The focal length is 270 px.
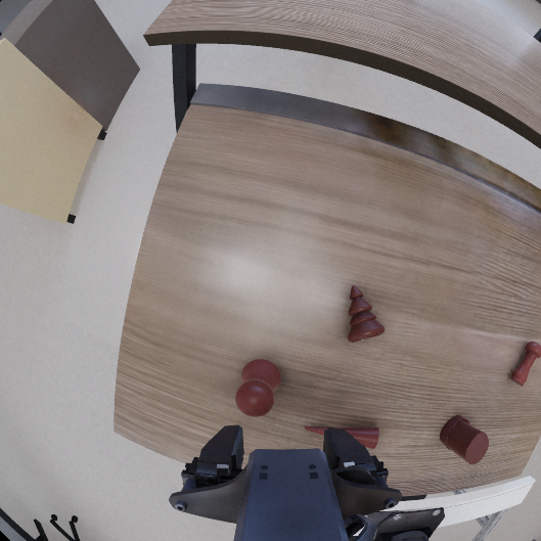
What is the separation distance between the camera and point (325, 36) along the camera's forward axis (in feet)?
0.43

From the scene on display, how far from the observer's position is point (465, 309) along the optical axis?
24.0 centimetres

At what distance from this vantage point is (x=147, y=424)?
10.10 inches

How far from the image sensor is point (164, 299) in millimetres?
261

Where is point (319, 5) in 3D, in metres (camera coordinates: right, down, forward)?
(0.036, -0.205, 0.135)

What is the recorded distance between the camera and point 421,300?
244 mm

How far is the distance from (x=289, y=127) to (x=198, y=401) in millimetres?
306

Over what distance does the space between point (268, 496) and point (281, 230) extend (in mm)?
223

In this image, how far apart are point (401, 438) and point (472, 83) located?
347 mm

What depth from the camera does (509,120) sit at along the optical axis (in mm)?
127

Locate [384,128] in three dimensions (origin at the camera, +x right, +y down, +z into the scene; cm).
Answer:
(12.4, -15.5, 24.9)

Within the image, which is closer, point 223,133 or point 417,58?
point 417,58

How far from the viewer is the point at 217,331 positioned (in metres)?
0.26

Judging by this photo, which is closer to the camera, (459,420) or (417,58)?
(417,58)

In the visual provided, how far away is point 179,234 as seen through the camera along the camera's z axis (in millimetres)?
263

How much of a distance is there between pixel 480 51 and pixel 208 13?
0.766ft

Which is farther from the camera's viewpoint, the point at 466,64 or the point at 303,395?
the point at 303,395
